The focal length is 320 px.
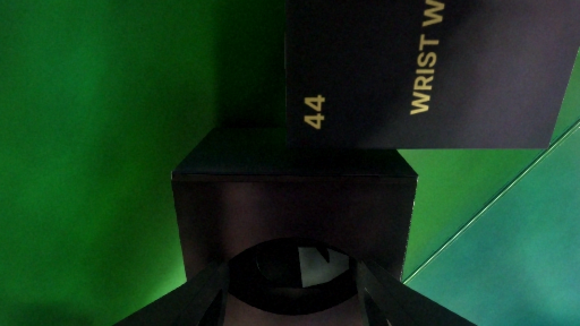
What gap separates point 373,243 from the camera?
0.416 feet

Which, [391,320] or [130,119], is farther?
[130,119]

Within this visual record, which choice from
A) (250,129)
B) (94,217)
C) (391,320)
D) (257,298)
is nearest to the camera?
(391,320)

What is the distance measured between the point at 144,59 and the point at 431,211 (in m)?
0.19

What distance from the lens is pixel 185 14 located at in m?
0.16

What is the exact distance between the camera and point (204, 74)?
0.575 feet

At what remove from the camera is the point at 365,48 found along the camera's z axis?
0.11 m

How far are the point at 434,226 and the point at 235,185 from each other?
15.1 centimetres

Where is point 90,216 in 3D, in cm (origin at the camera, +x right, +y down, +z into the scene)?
(-13.0, 3.5, 20.9)

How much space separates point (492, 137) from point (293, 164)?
0.07 meters

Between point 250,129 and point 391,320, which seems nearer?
point 391,320

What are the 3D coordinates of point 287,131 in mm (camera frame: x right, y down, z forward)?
(-1, -11, 117)

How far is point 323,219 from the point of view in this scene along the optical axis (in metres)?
0.12

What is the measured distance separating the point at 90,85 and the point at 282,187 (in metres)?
0.14

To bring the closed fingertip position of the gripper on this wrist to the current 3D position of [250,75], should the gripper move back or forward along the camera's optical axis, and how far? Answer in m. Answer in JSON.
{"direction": "forward", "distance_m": 0.035}

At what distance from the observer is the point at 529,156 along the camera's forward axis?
0.19 metres

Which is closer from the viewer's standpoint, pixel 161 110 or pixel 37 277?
pixel 161 110

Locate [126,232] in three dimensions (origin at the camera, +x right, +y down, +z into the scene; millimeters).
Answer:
(-109, 46, 213)

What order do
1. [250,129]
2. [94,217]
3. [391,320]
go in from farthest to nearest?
[94,217]
[250,129]
[391,320]

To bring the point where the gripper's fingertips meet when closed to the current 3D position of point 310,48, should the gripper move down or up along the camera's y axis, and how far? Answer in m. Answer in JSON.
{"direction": "up", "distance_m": 0.083}

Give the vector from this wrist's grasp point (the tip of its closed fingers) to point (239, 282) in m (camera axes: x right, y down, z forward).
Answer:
(-0.025, 0.012, 0.012)

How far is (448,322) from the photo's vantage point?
0.263ft

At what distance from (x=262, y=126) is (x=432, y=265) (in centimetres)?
14.9

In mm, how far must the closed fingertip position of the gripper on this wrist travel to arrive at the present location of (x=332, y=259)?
18

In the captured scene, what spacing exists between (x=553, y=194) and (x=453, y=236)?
64 millimetres

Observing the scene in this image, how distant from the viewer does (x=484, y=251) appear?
21.5cm

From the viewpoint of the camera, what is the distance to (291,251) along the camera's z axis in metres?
0.14
